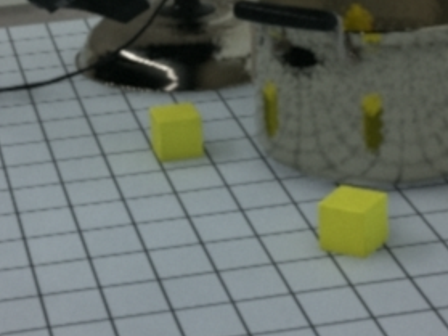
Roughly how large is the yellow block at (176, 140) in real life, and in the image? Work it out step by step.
Real span ≈ 4.5 cm
Edges: (174, 104), (178, 160)
Span in pixels = √((178 - 174)² + (160 - 104)²) = 56 px
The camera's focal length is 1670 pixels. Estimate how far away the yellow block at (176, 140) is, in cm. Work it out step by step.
Distance = focal length × real span / span in pixels = 1670 × 4.5 / 56 = 134.2 cm
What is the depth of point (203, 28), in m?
1.465
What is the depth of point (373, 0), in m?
1.357
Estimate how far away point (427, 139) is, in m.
1.191
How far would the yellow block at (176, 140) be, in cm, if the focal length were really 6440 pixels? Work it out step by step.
Distance = focal length × real span / span in pixels = 6440 × 4.5 / 56 = 517.5 cm
